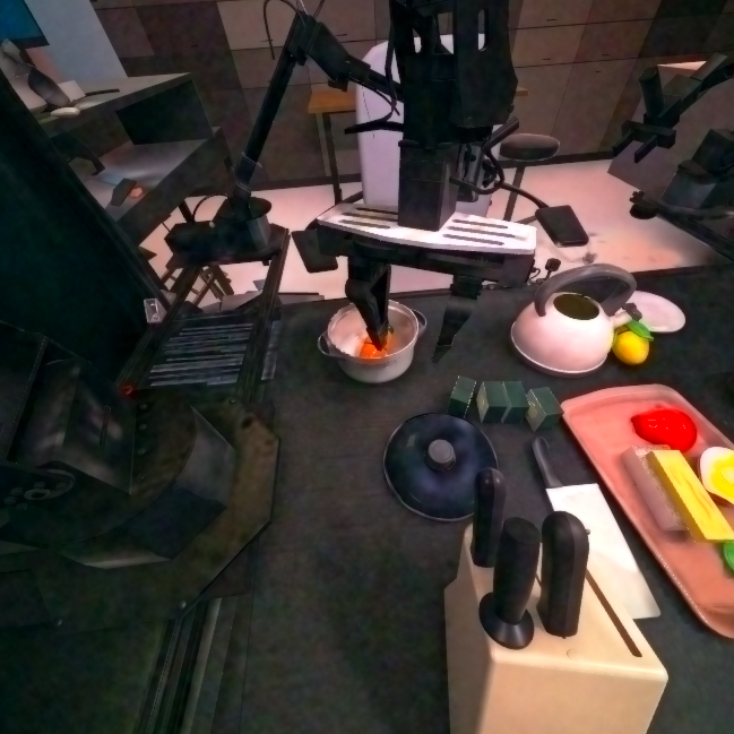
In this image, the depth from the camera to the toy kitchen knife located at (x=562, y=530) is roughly 4.4 inches.
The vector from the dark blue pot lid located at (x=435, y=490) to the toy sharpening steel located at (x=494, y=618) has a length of 6.2 inches.
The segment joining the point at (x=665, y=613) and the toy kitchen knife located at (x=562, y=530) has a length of 9.0 inches.
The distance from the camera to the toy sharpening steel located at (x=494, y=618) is 4.8 inches.
